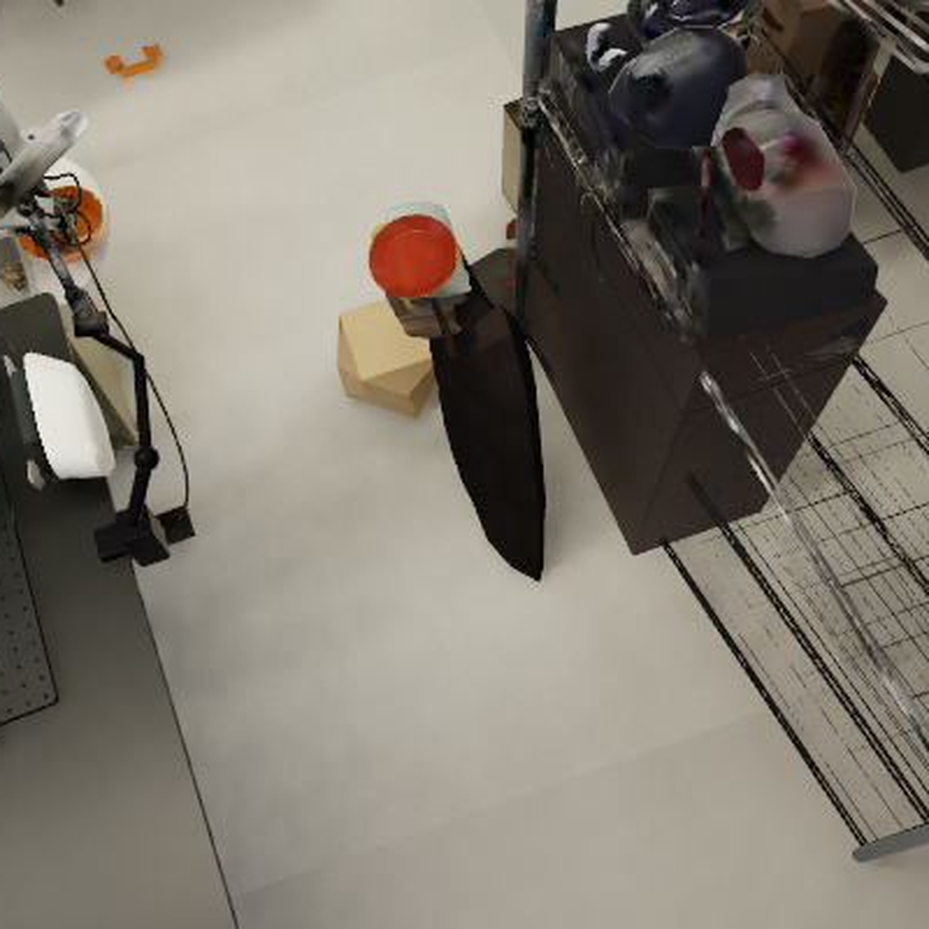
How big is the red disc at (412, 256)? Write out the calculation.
Physical size ≈ 14.0 cm
Edges: (369, 256), (457, 256)
Size in pixels = 457 − 369 = 88 px
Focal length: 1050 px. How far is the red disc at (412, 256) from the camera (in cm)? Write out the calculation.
Depth = focal length × physical size / size in pixels = 1050 × 14.0 / 88 = 167.0 cm
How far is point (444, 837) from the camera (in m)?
1.945
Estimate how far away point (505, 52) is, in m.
2.755
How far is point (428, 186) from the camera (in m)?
2.596
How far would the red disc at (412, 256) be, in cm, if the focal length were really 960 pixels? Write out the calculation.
Depth = focal length × physical size / size in pixels = 960 × 14.0 / 88 = 152.7 cm
